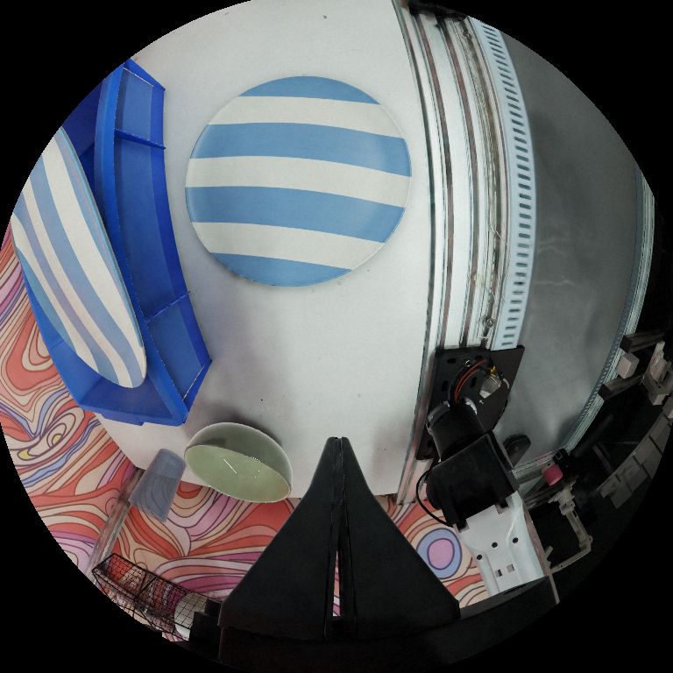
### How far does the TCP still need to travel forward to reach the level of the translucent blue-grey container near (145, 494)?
1.5 inches

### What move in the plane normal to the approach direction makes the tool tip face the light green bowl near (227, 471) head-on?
Left: 7.0 inches / down: 10.1 inches

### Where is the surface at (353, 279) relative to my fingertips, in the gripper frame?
Right: 0.7 inches / up: 1.3 inches / forward: 6.0 inches

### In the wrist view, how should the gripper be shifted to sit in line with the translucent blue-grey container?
Left: 13.1 inches / down: 10.9 inches

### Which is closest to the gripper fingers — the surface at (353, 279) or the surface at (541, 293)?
The surface at (353, 279)

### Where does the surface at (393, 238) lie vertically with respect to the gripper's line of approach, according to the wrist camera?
Up: 2.8 inches

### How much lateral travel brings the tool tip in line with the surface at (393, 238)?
Right: 2.0 inches

